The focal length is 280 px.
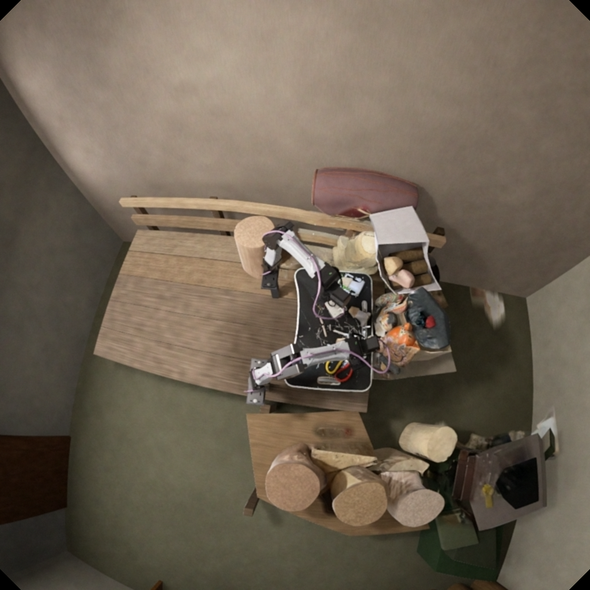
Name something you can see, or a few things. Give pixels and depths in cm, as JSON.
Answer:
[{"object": "log", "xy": [365, 499], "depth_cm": 106.6}]

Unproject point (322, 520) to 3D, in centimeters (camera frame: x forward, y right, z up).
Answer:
(126.3, 16.6, -134.1)

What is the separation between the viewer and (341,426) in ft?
4.89

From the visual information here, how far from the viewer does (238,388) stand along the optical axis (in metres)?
1.52

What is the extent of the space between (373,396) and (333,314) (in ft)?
4.35

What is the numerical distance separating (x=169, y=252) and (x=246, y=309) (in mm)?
758

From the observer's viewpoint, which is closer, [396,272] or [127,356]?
[396,272]

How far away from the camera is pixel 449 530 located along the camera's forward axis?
3.783 feet

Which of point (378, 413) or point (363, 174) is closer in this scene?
point (363, 174)

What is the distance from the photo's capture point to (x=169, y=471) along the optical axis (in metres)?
1.83

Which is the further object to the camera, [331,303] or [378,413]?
[378,413]

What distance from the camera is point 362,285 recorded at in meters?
1.34

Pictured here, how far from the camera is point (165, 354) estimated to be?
1.59 meters

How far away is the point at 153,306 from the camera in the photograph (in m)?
1.71

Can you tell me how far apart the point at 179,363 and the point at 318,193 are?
1285 mm

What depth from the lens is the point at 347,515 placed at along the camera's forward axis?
103.3 centimetres

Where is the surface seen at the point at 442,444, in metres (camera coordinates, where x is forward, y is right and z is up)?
(1.453, 0.961, -0.976)

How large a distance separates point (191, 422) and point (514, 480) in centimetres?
239.9
